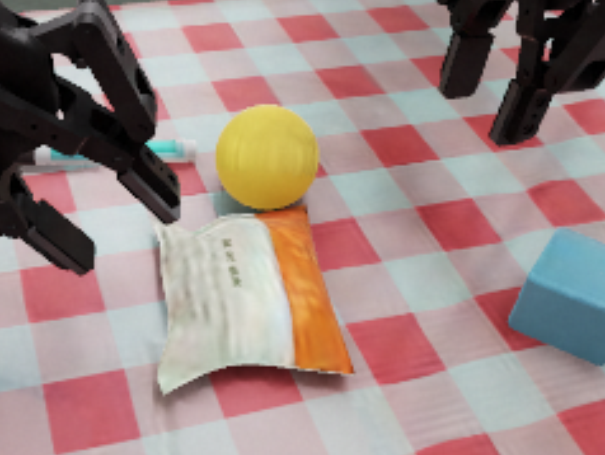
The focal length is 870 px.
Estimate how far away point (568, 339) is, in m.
0.452
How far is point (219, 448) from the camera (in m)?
0.401
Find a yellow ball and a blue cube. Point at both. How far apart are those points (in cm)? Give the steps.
Yellow ball: pixel (265, 146), depth ≈ 48.9 cm
Blue cube: pixel (578, 280), depth ≈ 44.2 cm
Offset in the image plane ≈ 17.3 cm
Depth offset = 48.9 − 44.2 = 4.7 cm
Distance = √(offset in the image plane² + depth offset²) = √(17.3² + 4.7²) = 17.9 cm
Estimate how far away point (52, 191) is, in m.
0.528
